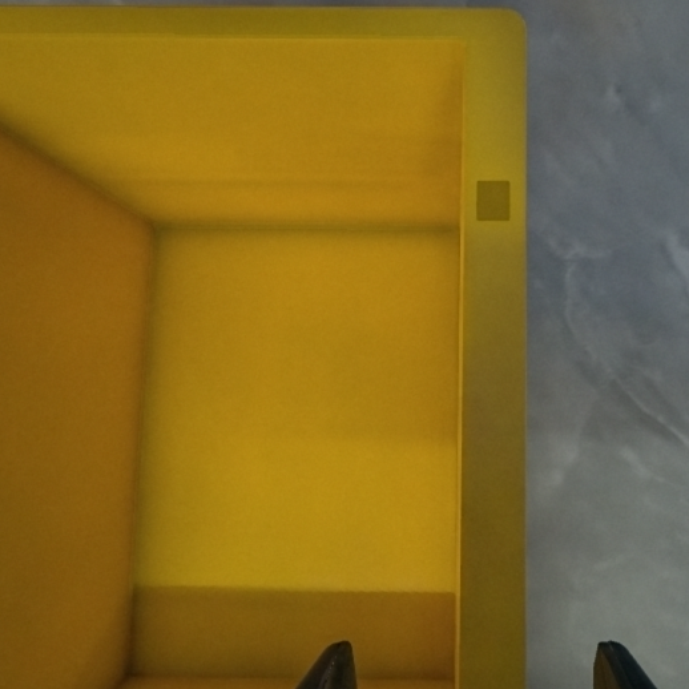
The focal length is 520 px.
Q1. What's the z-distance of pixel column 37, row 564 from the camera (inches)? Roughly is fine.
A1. 6 inches

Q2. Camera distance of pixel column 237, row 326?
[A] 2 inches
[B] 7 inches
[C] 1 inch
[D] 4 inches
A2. B

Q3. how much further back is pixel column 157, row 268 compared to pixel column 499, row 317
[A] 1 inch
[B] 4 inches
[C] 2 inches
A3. B

